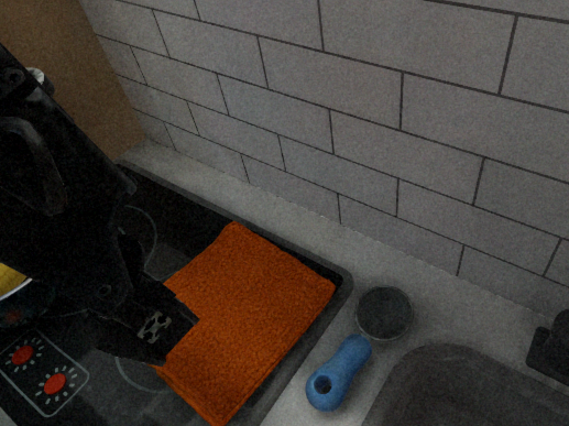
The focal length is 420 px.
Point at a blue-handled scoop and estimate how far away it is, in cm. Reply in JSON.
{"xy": [381, 308], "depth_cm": 27.8}
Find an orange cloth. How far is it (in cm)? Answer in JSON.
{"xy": [245, 327], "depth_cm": 26.7}
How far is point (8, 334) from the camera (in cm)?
28.1
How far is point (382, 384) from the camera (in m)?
0.248
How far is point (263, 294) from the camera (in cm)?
28.3
